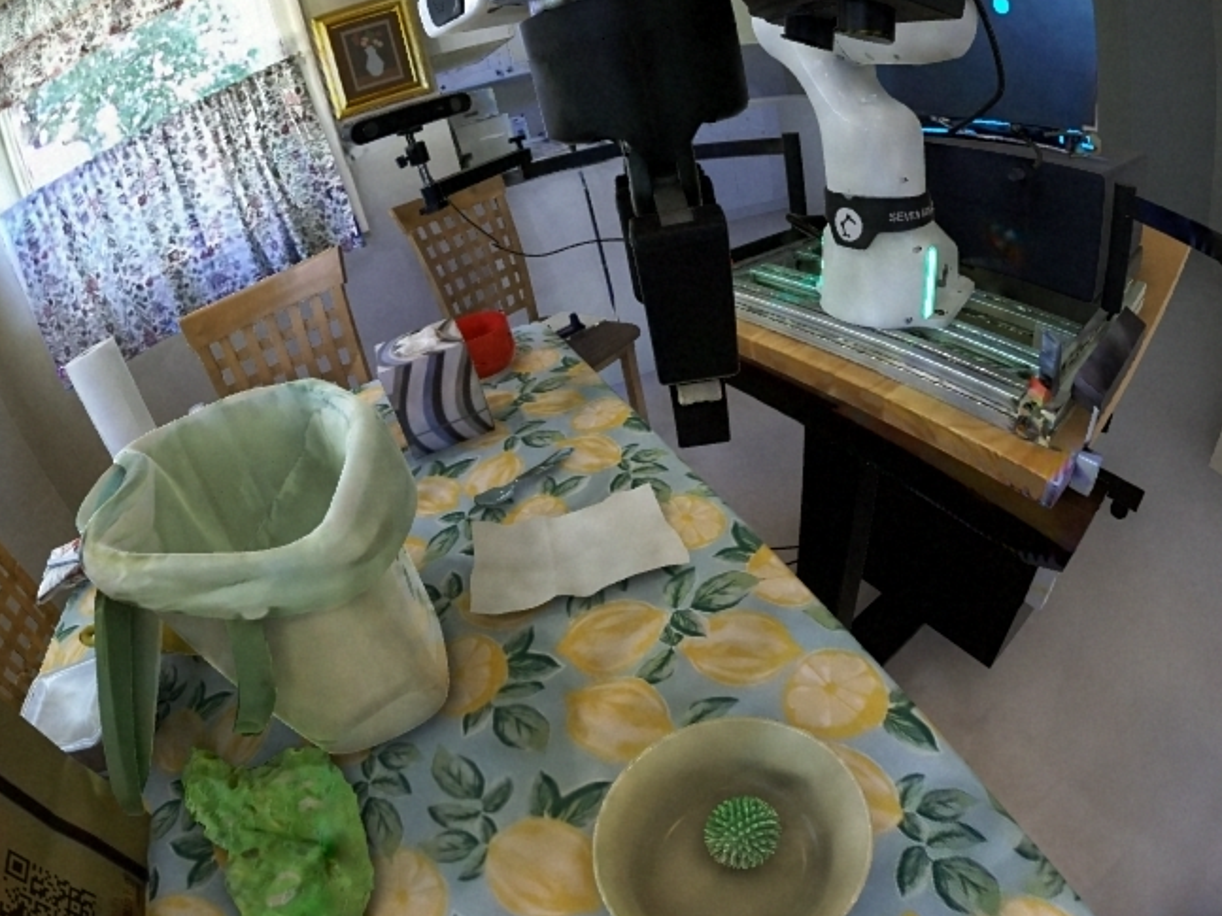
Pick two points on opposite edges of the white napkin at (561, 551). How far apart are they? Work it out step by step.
Actual size ≈ 18.7 cm
Opposite edges: (472, 571), (672, 528)
Size in the image = √((672 − 472)² + (571 − 528)²) = 205 px
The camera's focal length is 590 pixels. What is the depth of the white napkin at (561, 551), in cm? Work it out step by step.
Distance from the camera = focal length × actual size ÷ size in the image = 590 × 18.7 ÷ 205 = 53.8 cm
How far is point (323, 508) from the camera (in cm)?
51.7
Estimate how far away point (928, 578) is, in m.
0.991
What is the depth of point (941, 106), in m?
0.624
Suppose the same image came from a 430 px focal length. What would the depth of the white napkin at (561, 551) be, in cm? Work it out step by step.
Distance from the camera = focal length × actual size ÷ size in the image = 430 × 18.7 ÷ 205 = 39.2 cm
